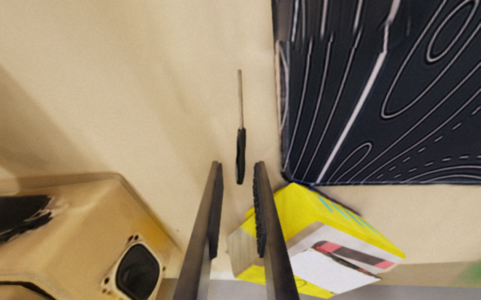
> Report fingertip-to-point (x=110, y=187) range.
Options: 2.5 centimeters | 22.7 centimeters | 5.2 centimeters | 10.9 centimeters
10.9 centimeters
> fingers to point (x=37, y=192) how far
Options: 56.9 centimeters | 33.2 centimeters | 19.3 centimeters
19.3 centimeters
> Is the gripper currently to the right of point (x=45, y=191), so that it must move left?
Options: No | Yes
Yes
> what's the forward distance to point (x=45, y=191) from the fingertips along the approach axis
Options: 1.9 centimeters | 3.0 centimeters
1.9 centimeters
